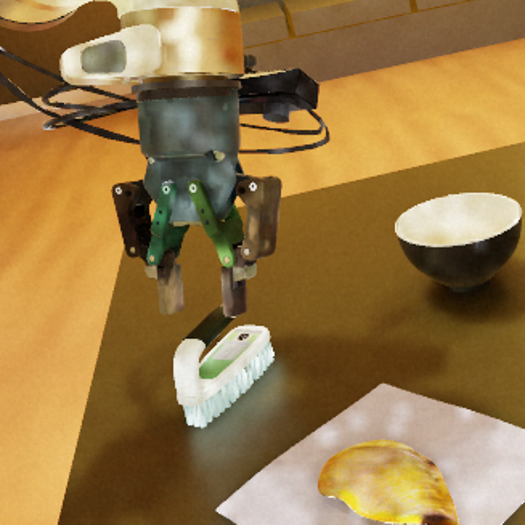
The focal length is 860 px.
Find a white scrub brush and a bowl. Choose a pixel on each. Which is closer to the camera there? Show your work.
White scrub brush: pixel (227, 360), depth ≈ 68.6 cm
Bowl: pixel (432, 231), depth ≈ 82.7 cm
Compare the depths: 68.6 < 82.7
Answer: white scrub brush
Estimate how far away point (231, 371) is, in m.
0.67
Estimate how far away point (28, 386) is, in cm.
232.2
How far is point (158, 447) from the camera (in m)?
0.64
